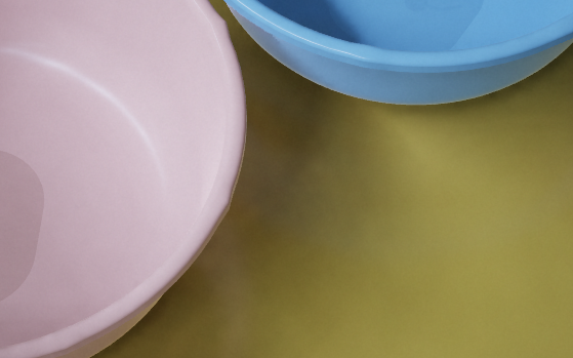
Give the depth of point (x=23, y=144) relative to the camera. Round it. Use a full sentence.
The distance from the camera to point (x=23, y=144) comes out to 1.4 meters.

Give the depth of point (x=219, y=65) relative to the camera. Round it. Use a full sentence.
The distance from the camera to point (x=219, y=65) comes out to 1.3 meters.

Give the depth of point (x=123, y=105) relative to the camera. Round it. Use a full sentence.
The distance from the camera to point (x=123, y=105) comes out to 1.4 meters.

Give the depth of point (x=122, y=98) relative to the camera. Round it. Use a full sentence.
The distance from the camera to point (x=122, y=98) comes out to 1.4 meters.

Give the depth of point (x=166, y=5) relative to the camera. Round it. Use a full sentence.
The distance from the camera to point (x=166, y=5) comes out to 1.3 meters.

